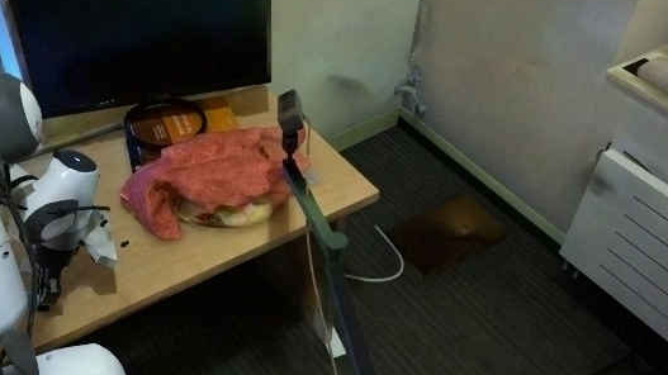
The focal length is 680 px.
> distance from the red cloth @ (240,177) to the surface at (295,292) (meters)? Just the number.
0.86
> How far into the scene is the red cloth @ (240,177), counting from the camera (meters)? Just the number.
1.46
> What's the distance to the surface at (559,122) from the camera position (meters)? Just the number.
2.36
> Would the surface at (652,303) be farther from the viewpoint than the surface at (460,44)? Answer yes or no.
no
> How far is the surface at (403,13) from where the picture was taken (meters)? Just the number.
2.70
> I want to know how far the surface at (388,200) is from the camera. (Unit: meters) Just the number.
2.74
